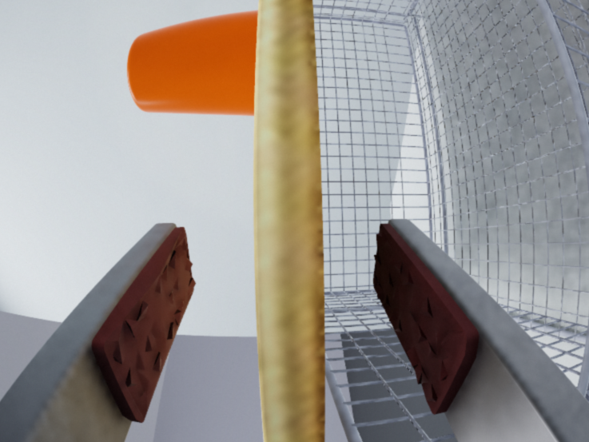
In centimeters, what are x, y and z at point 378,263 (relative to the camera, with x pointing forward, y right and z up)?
(6.8, 1.9, -0.9)

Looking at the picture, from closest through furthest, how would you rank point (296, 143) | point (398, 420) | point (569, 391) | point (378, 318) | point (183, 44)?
point (569, 391) → point (296, 143) → point (398, 420) → point (183, 44) → point (378, 318)

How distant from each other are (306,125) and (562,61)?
0.088m

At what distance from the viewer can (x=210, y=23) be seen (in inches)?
5.84

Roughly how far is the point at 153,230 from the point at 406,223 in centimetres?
5.5

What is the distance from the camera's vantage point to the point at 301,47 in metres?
0.044

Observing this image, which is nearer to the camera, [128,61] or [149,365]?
[149,365]

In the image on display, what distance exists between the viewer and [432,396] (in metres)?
0.038

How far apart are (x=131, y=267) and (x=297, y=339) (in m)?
0.030

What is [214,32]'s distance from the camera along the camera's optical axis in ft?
0.480

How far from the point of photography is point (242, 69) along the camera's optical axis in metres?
0.151

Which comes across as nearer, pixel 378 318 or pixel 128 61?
pixel 128 61

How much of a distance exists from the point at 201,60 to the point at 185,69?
10 mm

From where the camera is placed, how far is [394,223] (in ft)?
0.221

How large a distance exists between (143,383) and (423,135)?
0.343 metres

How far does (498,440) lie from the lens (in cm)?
2.5

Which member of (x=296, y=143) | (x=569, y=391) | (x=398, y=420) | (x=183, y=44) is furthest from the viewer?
(x=183, y=44)

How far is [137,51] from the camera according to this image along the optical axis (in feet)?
0.489

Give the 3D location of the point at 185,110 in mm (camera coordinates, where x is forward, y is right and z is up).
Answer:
(177, -67, 67)

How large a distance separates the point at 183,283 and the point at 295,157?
3.9 centimetres

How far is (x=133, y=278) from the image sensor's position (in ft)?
0.149

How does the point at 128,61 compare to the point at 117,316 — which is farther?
the point at 128,61

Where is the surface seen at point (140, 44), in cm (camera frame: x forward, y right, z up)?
(15.0, -9.0, 10.3)
